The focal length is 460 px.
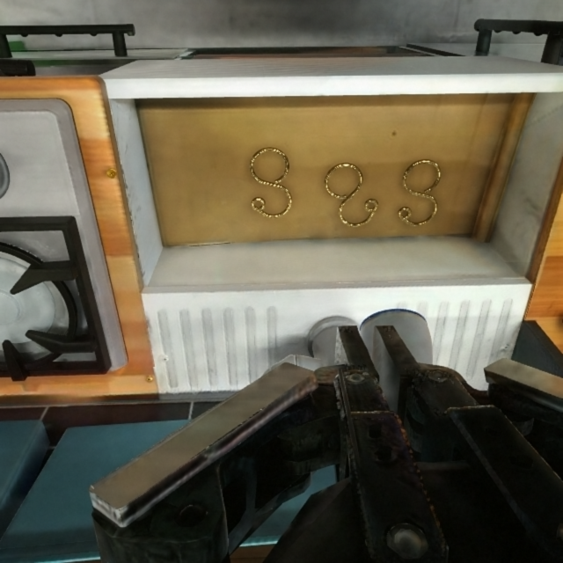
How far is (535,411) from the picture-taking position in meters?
0.11

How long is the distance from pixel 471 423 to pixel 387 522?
0.04 meters

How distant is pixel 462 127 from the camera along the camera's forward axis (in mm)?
408

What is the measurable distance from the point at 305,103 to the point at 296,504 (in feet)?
1.00

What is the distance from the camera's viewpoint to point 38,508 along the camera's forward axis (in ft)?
0.99

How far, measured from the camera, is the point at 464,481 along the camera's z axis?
0.294ft

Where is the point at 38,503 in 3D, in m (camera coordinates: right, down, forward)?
(-0.159, 0.146, 0.304)

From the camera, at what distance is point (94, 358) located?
39.4 centimetres

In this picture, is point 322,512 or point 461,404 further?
point 461,404

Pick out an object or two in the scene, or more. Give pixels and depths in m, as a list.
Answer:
- brown rectangular panel (190, 178): 0.423 m
- gold hook (252, 160): 0.413 m

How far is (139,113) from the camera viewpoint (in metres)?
0.39

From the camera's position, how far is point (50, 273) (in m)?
0.33

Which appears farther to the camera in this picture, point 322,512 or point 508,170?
point 508,170

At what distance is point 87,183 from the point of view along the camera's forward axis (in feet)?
1.08

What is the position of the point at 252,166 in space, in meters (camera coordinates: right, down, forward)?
(-0.026, -0.103, 0.417)

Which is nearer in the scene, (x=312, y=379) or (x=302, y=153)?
(x=312, y=379)

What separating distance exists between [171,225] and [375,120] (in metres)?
0.21

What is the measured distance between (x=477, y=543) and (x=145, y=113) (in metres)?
0.39
